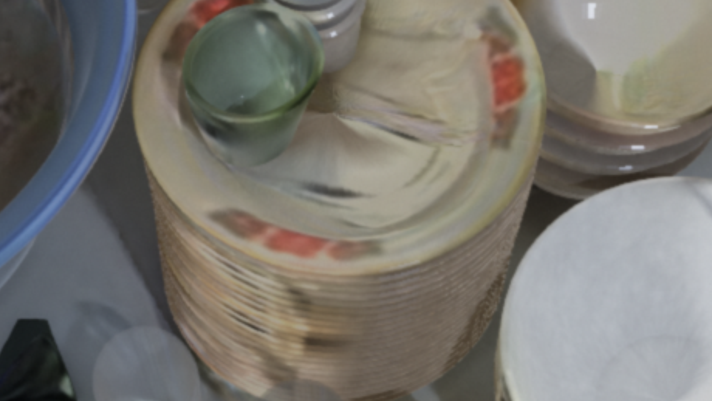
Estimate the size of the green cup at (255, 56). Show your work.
Actual span ≈ 7.7 cm
Edge pixels: (213, 153), (279, 4)
Span in the image = sqrt((279 - 213)^2 + (153 - 4)^2) = 163 px
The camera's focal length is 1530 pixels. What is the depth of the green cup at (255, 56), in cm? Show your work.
Distance from the camera = focal length * actual span / span in the image = 1530 * 7.7 / 163 = 72.3 cm
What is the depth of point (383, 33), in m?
0.785
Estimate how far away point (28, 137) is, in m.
0.853
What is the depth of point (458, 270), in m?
0.734
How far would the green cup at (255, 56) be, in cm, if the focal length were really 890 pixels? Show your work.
Distance from the camera = focal length * actual span / span in the image = 890 * 7.7 / 163 = 42.0 cm
